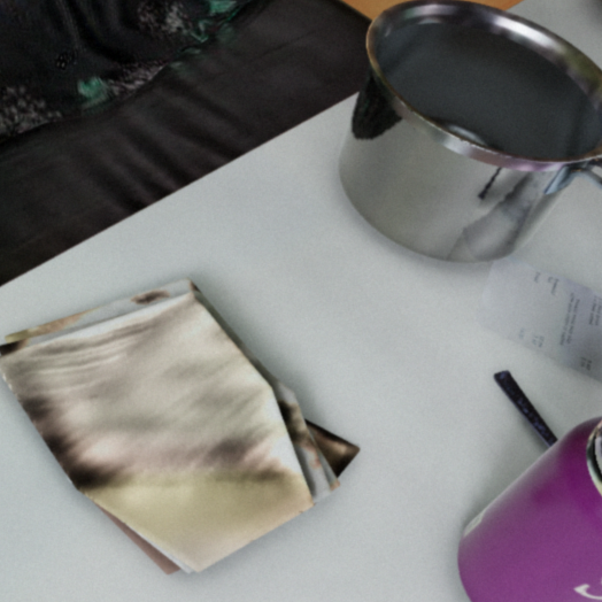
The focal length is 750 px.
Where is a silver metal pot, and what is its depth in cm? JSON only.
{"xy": [429, 152], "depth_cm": 45.3}
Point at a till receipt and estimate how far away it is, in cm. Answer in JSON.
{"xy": [596, 322], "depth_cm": 50.9}
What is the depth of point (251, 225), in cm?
50.7
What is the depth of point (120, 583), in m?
0.347
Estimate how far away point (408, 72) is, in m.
0.564
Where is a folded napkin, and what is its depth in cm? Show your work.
Location: (174, 445)
Endpoints: (73, 484), (253, 367)
Apparent span = sqrt((253 - 73)**2 + (484 - 367)**2) = 215 px
Actual span ~ 10.9 cm
Distance from the camera = focal length * actual span / apparent span = 750 * 10.9 / 215 = 38.0 cm
